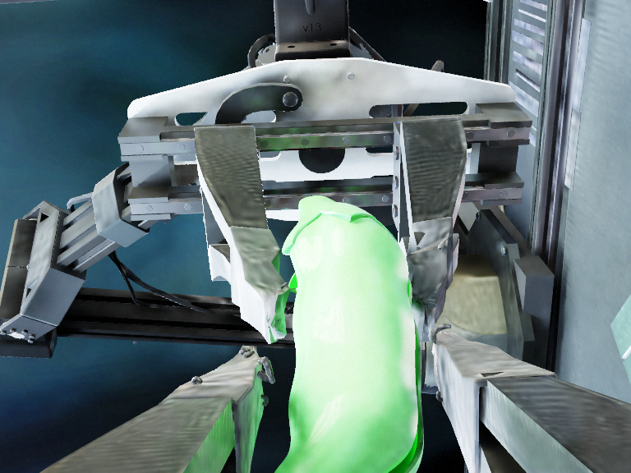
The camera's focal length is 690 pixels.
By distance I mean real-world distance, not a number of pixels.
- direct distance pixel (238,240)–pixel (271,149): 6.9 centimetres.
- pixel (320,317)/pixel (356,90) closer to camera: Pixel (320,317).
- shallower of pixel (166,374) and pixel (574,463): Pixel (574,463).
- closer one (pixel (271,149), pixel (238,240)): Pixel (238,240).
